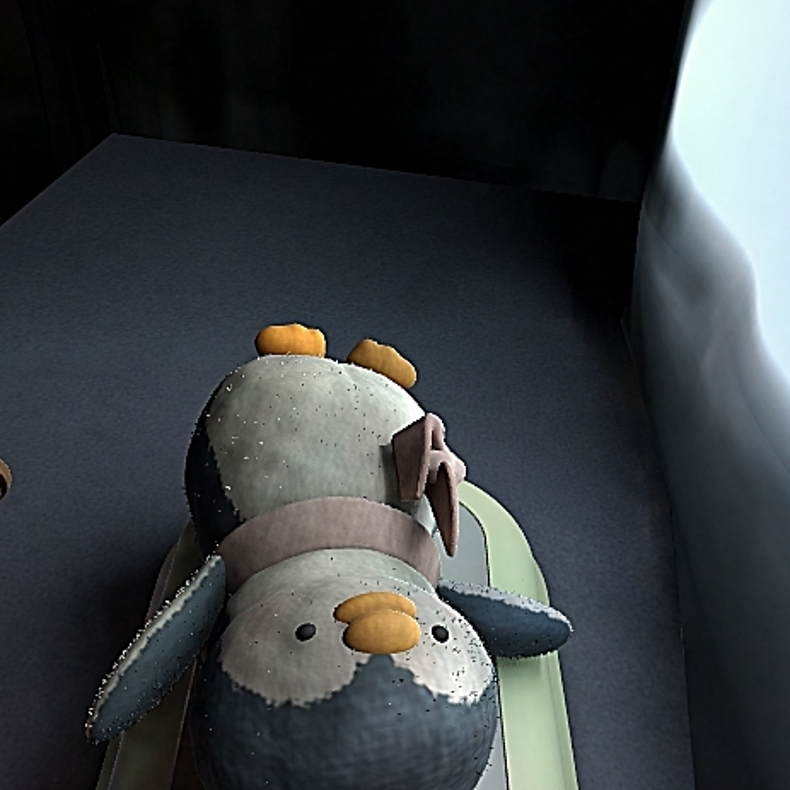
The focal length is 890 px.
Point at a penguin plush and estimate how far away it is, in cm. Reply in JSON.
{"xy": [316, 575], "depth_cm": 32.5}
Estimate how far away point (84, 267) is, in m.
0.764
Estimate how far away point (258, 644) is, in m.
0.299
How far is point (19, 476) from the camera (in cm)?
55.8
